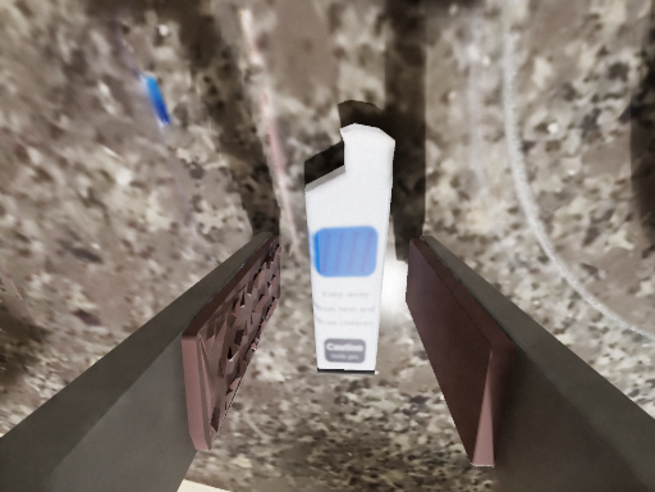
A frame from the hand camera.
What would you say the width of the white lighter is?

It's about 0.022 m across.

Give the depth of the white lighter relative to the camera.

I'd say 0.106 m.

